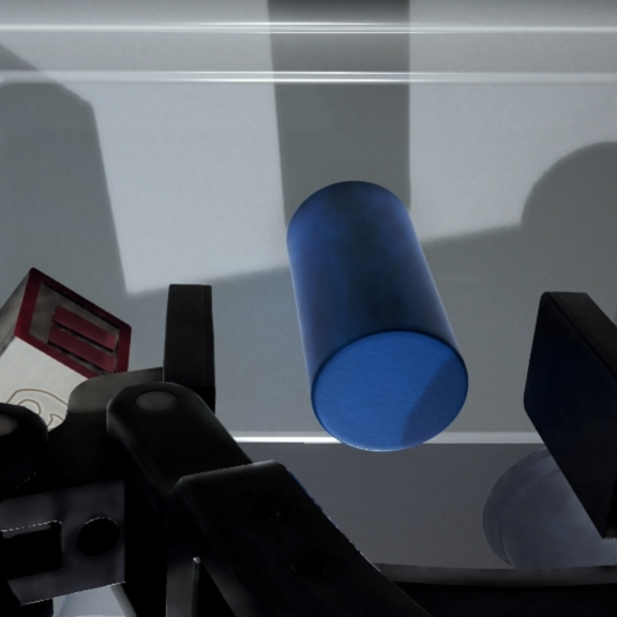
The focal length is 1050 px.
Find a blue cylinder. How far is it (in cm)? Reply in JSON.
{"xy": [344, 234], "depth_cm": 22.0}
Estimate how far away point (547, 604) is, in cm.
9.7
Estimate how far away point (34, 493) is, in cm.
11.7
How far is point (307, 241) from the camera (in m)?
0.228
